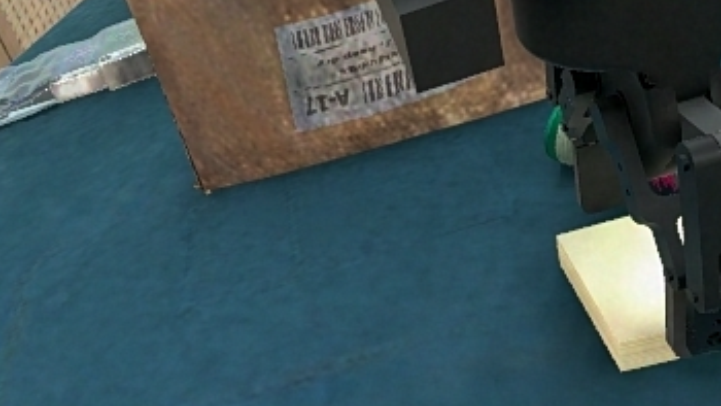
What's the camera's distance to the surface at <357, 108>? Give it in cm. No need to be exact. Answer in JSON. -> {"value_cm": 51}
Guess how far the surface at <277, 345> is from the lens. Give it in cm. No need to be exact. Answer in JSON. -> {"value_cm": 40}
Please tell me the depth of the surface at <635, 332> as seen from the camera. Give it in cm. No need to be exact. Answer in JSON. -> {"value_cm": 34}
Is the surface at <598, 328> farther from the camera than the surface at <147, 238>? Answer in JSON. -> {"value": false}
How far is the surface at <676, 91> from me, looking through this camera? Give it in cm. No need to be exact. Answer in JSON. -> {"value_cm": 28}
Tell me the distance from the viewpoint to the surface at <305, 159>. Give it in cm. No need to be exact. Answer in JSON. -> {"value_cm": 52}
